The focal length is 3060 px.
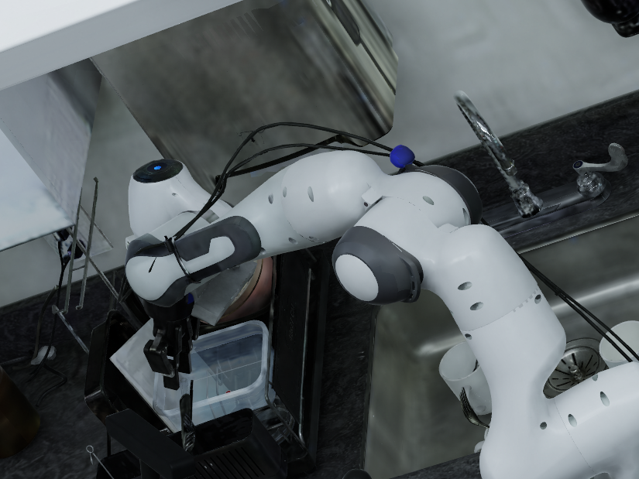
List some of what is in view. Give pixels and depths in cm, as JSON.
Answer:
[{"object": "tap spout", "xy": [502, 162], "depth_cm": 432.7}, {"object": "black container", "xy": [308, 310], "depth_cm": 457.6}]

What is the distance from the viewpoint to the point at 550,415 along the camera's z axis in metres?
3.76

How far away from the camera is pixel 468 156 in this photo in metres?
4.59

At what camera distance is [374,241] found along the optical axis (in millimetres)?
3720

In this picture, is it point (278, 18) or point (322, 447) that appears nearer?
point (278, 18)

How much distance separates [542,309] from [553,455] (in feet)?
0.59

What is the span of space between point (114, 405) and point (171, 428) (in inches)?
4.49

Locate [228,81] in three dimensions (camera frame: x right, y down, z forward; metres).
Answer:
(-0.126, -0.220, 4.251)

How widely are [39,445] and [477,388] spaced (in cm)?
73.3

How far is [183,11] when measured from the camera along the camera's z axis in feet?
8.93

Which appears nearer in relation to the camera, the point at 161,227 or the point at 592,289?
the point at 161,227

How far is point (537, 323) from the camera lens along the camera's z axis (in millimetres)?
3719

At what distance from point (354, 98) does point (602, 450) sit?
0.77 metres

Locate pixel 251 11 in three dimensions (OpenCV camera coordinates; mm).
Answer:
(-93, -311, 4170)

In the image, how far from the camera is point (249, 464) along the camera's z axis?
4332 millimetres

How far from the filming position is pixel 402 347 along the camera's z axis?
4.66 metres

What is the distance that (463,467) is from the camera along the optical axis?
4.28 meters

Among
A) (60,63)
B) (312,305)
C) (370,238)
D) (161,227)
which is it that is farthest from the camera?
(312,305)
